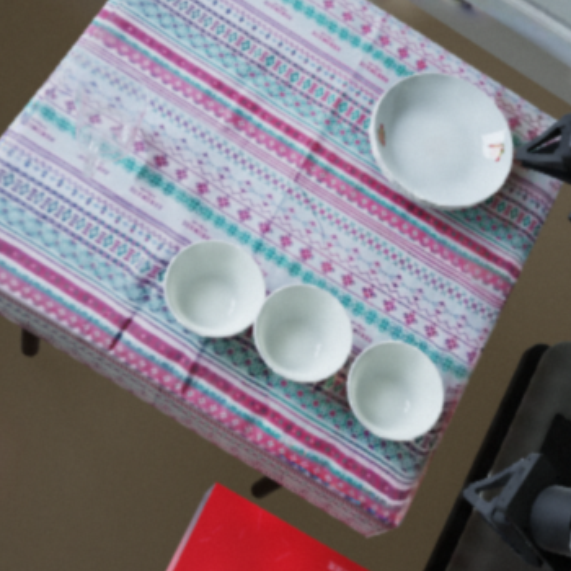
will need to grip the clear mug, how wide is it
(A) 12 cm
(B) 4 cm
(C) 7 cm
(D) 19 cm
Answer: (C)
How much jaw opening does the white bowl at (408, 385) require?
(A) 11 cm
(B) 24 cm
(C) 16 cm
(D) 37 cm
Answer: (A)
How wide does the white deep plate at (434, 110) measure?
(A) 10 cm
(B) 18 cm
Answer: (B)
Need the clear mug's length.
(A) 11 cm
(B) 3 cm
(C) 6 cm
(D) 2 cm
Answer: (A)
